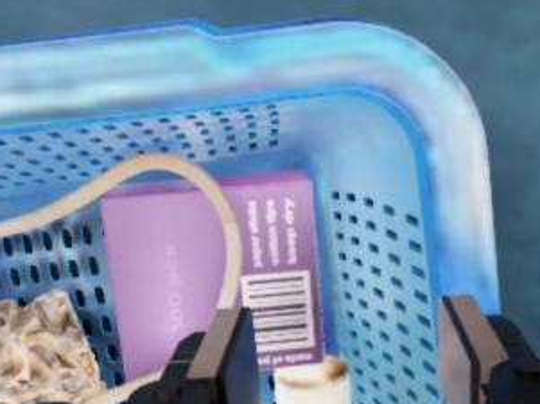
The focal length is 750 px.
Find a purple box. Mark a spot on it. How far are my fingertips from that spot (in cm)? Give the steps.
Where the fingertips would meet: at (347, 353), depth ≈ 15.7 cm
Purple box: at (185, 263), depth ≈ 24.8 cm
Ahead = object depth - fingertip depth = 24.8 - 15.7 = 9.1 cm
Right of the fingertips ≈ -5.2 cm
Down from the fingertips ≈ -2.5 cm
Distance = √(ahead² + right² + down²) = √(9.1² + (-5.2)² + (-2.5)²) = 10.8 cm
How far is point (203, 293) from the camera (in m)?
0.251
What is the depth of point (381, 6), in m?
0.282
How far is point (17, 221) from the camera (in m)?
0.260
